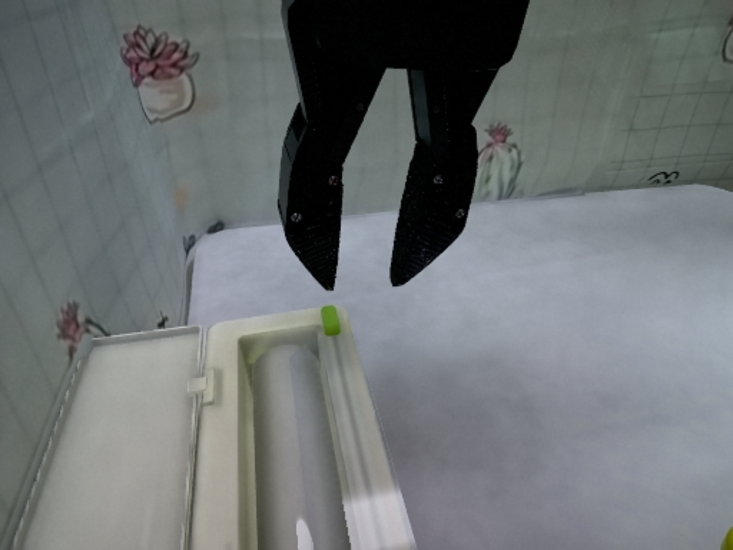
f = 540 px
deeper object, the wrap roll at (269, 388) vs the point at (96, 463)	wrap roll at (269, 388)
the point at (425, 163) depth (from camera) (centimetres)	25.7
d(the point at (96, 423), the wrap roll at (269, 388)) (centimetres)	9.1
